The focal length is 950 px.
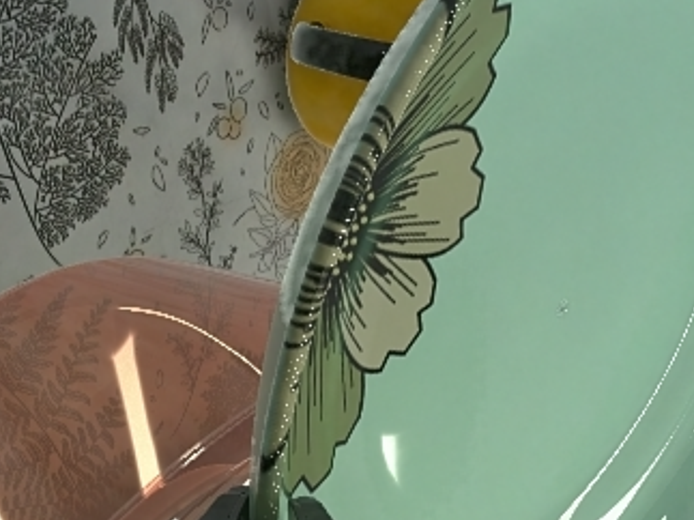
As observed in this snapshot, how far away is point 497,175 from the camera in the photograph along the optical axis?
17.5 centimetres

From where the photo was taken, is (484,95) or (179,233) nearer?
(484,95)

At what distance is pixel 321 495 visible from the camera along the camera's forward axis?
0.162m

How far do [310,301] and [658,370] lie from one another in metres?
0.157

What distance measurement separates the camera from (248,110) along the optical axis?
384 mm

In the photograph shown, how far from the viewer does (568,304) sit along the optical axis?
0.669 feet

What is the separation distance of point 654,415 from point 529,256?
0.276 ft

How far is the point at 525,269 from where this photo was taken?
18.9 centimetres

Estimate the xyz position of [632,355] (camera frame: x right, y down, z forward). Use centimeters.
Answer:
(6.8, 2.3, 23.4)

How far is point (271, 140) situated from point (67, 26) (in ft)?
0.367

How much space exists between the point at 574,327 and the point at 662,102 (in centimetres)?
4.9

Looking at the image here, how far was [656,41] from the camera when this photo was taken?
19.6 centimetres

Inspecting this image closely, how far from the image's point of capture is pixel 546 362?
0.206 metres

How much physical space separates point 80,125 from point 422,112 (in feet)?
0.670

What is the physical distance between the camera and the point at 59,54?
310 millimetres

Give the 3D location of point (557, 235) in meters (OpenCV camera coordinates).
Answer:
(0.041, -0.004, 0.193)

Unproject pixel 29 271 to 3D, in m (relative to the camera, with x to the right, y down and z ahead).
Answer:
(-0.112, 0.004, 0.326)

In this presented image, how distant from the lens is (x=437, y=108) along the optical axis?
15.4 cm
